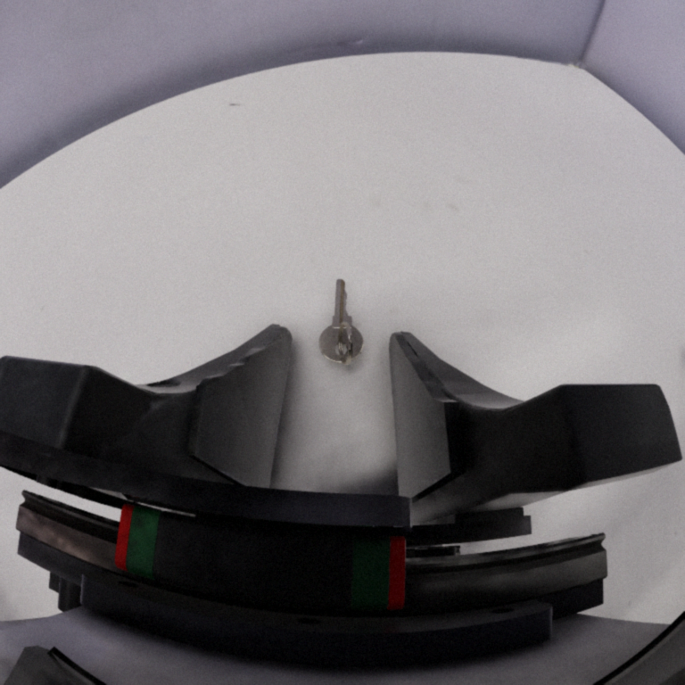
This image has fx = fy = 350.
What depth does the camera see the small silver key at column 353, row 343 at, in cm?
Maybe 15.5 cm.
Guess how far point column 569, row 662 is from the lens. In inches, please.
Point column 569, row 662 sits about 0.6 in away.
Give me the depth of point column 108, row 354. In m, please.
Approximately 0.156 m.
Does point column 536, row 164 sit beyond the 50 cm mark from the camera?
nope
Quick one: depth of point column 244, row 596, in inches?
It's roughly 1.0 in from the lens.
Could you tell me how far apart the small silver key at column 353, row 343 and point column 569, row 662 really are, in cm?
I'd say 14.3 cm.
